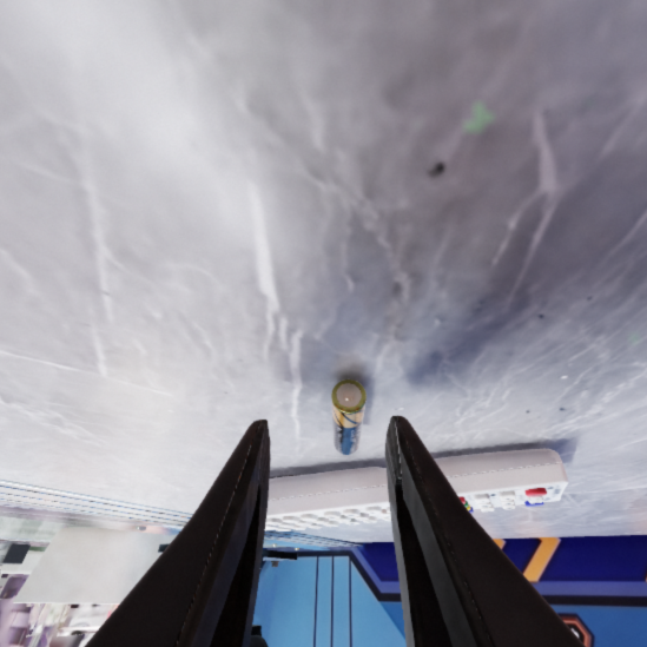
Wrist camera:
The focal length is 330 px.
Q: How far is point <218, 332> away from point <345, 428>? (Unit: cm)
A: 5.0
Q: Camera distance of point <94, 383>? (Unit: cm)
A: 11.3
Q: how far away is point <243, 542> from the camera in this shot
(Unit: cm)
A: 7.1
